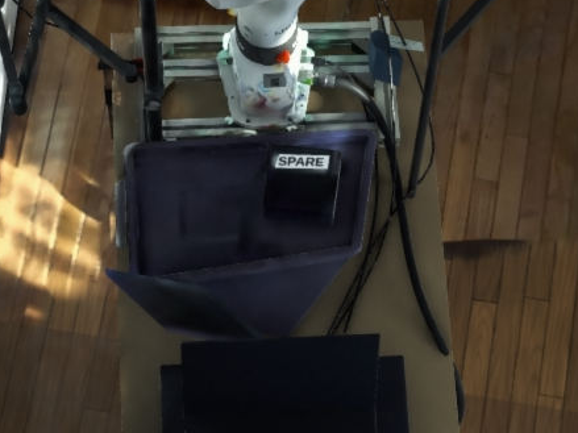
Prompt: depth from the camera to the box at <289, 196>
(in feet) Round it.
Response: About 14 ft

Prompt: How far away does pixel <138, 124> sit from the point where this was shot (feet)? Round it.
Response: About 14 ft

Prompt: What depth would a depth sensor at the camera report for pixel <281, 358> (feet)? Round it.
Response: About 13 ft

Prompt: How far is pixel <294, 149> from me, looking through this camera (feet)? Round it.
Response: About 14 ft

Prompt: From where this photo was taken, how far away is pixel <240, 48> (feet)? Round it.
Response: About 14 ft

